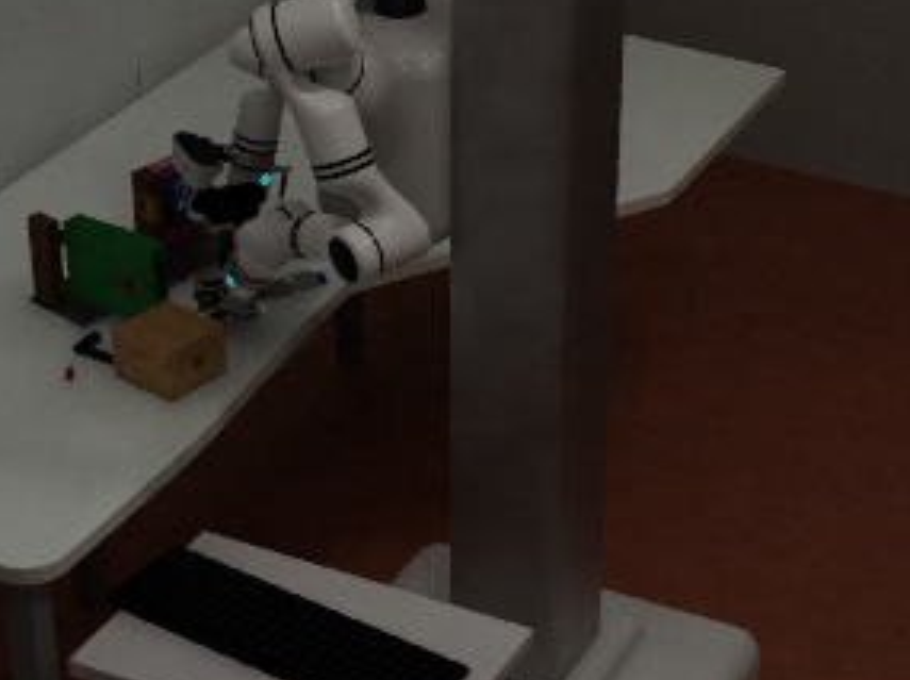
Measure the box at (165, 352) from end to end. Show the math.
True span ≈ 15.1 cm
Edge pixels: (118, 379), (221, 322)
Apparent span = sqrt((221 - 118)^2 + (379 - 322)^2) = 118 px
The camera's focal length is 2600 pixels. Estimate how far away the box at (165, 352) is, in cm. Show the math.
Depth = focal length * true span / apparent span = 2600 * 15.1 / 118 = 332.7 cm
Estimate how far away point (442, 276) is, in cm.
512.3
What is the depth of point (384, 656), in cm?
304.4
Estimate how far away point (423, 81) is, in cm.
303.8
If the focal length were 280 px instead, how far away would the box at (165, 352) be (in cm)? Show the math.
Depth = focal length * true span / apparent span = 280 * 15.1 / 118 = 35.8 cm
